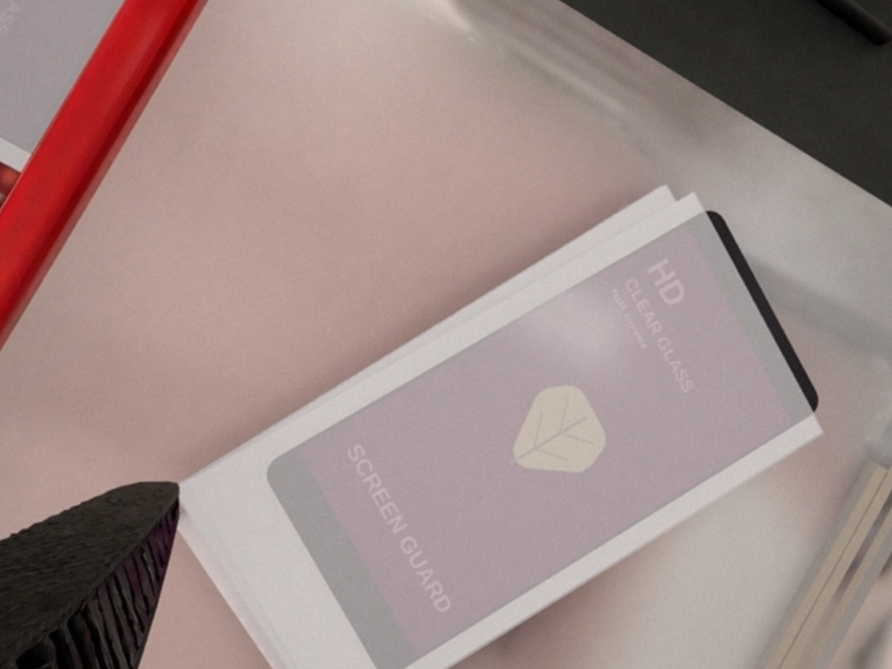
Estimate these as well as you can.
(1) How far must the jaws travel forward to reach the level of the screen protector at (x=729, y=245)?
A) 77 cm
B) 22 cm
C) 41 cm
D) 12 cm
Solution: D
(2) the move, not forward, that aims the claw at the screen protector at (x=729, y=245)?
A) right by 12 cm, down by 1 cm
B) left by 12 cm, down by 1 cm
Solution: A
(3) Compute the distance from the fingertips to the flat package at (x=541, y=395).
A) 13 cm
B) 6 cm
C) 28 cm
D) 3 cm
Solution: A
